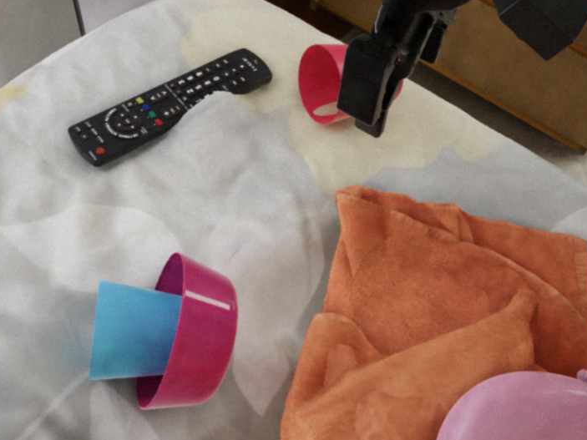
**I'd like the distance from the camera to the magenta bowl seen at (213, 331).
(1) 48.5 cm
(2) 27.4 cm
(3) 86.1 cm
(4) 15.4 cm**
(1) 48.5 cm

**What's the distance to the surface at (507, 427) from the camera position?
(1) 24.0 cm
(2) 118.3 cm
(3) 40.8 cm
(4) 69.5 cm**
(3) 40.8 cm

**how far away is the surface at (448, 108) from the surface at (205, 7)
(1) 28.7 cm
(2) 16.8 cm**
(1) 28.7 cm

